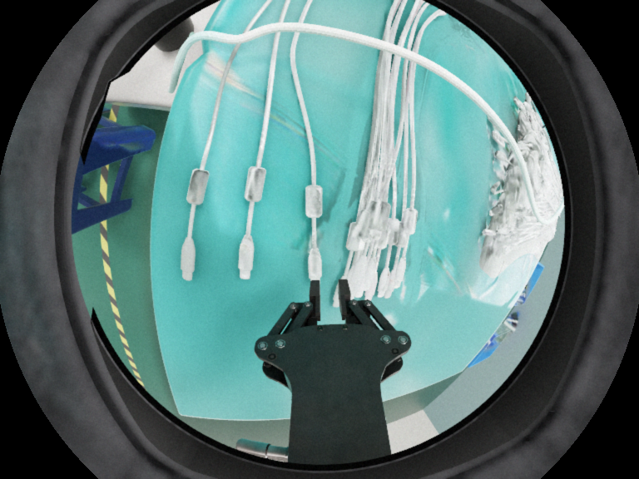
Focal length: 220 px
Prompt: Please report how much more distance separates the camera from pixel x=383, y=98 than from the white flexible cord at x=421, y=62. Roughly is fine. Say it as you would aloud.
Response: Six centimetres.

Prompt: Give the depth of pixel x=263, y=353 relative to the camera. Roughly is fine. Say it as you would aloud.
Response: Eleven centimetres.

Prompt: Is pixel x=393, y=37 further away from the camera than pixel x=178, y=46?
Response: No.

Prompt: Give me the range from the camera to pixel x=546, y=173. Roughly is fine. Say it as you would aloud.
Response: Thirty-one centimetres.

Prompt: Find the distance between pixel x=285, y=322 and the camera. Roughly is fine. Say it as you would aloud.
Response: Fourteen centimetres.

Prompt: Estimate the true distance between the white flexible cord at x=421, y=62 and pixel x=263, y=353. Roughly is fine. Say it as you would aloud.
Response: Twenty-four centimetres.

Prompt: Could you estimate how far pixel x=519, y=155 is from the camera? Roughly is fine. Say it as you would aloud.
Response: Seventeen centimetres.

Prompt: How far apart, point to point, are pixel x=393, y=37 and pixel x=285, y=322? Roughly is fine. Say it as you would aloud.
Response: Twenty-nine centimetres.

